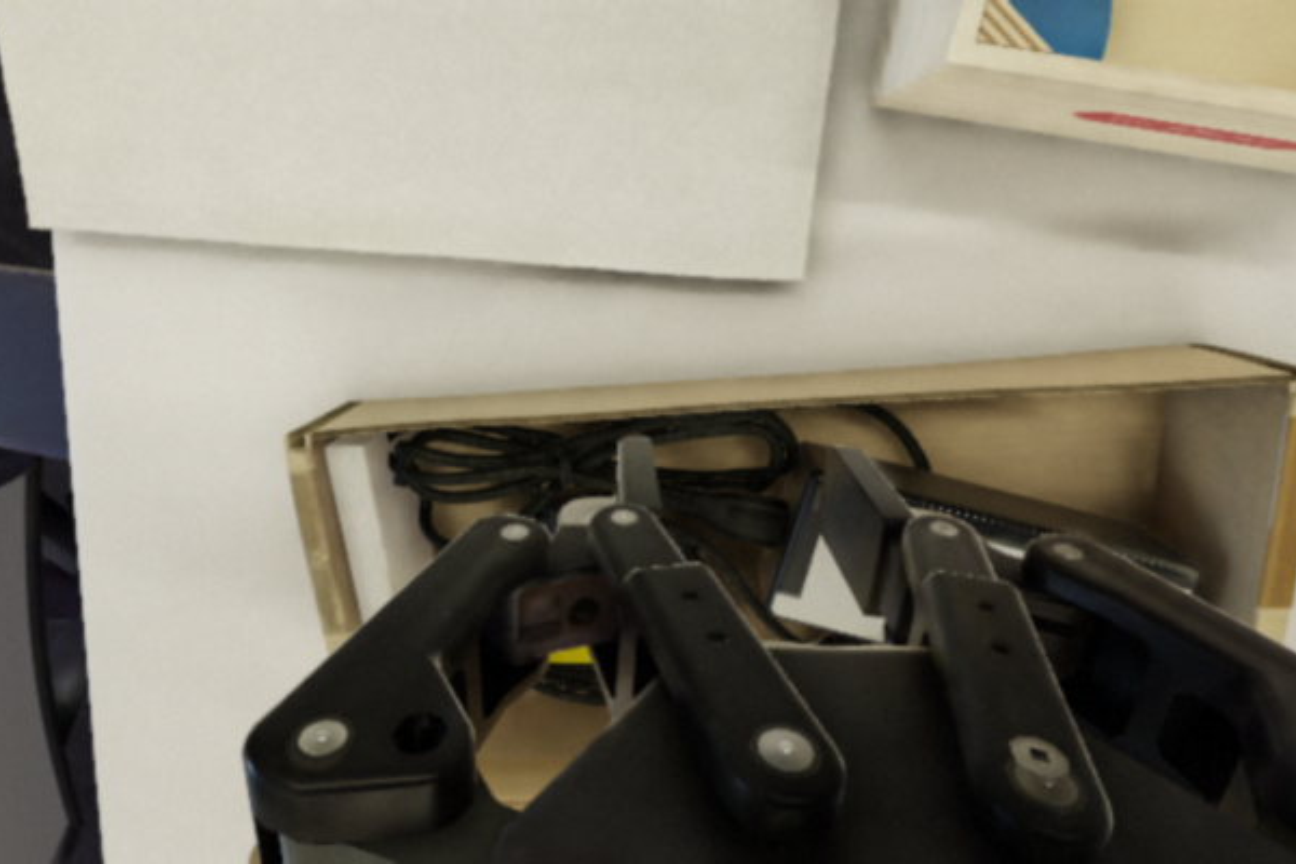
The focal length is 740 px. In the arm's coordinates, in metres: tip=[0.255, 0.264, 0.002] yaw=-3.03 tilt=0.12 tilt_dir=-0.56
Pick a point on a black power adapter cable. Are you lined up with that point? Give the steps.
Black power adapter cable: pixel (748, 597)
Going straight down, the gripper lands at: (723, 426)
Gap right in the image ~ 0.011 m
Gap up in the image ~ -0.047 m
Image right, in the arm's axes = (cos(yaw), sin(yaw)) = (cos(-3.03), sin(-3.03)) = (-0.994, -0.111)
Image up, in the arm's axes = (-sin(yaw), cos(yaw)) = (0.111, -0.994)
Move = gap right * image right + gap up * image up = 0.011 * (-0.994, -0.111) + (-0.047) * (0.111, -0.994) = (-0.016, 0.045) m
New position = tip + move = (0.255, 0.264) + (-0.016, 0.045) = (0.239, 0.309) m
Length of the move = sqrt((-0.016)**2 + 0.045**2) = 0.048 m
Lined up (within 0.02 m)? 0.048 >= 0.02, so no
